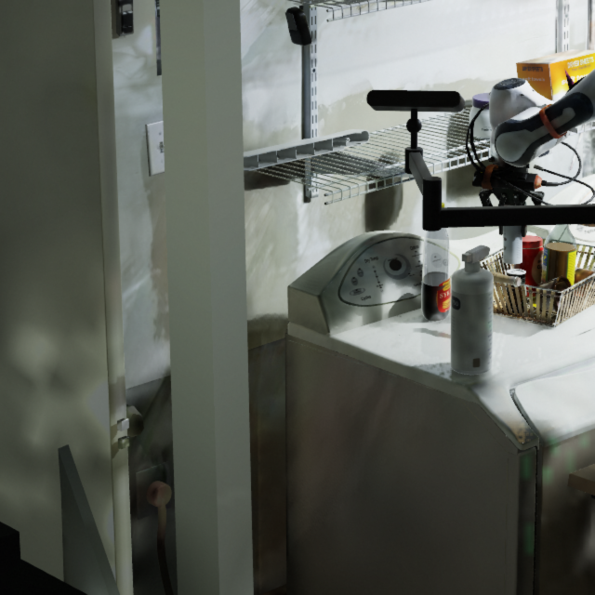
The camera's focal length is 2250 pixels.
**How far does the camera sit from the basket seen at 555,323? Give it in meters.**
About 4.70 m

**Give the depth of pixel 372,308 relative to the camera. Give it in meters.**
About 4.77 m

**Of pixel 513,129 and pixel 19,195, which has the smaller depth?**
Pixel 19,195

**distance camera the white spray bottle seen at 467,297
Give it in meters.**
About 4.40 m

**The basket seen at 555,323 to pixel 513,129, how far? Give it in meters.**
About 0.45 m

